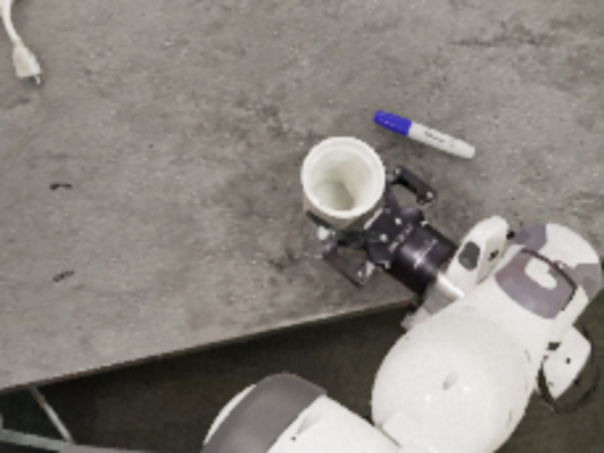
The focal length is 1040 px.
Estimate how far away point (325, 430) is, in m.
0.66
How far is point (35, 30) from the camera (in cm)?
135.5
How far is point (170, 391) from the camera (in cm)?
218.3
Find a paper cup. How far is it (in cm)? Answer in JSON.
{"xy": [357, 180], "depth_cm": 121.6}
